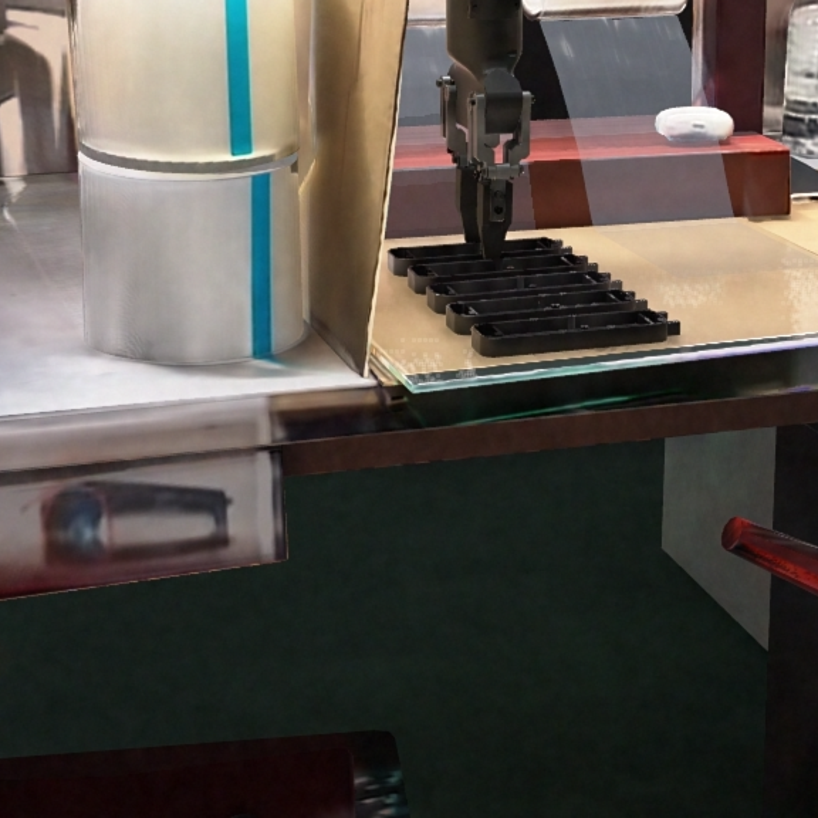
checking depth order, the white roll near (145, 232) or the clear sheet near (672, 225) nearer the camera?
The white roll is the nearer one.
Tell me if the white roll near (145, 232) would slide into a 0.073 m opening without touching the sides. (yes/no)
No
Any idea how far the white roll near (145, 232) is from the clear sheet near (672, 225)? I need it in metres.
They're about 0.44 m apart.
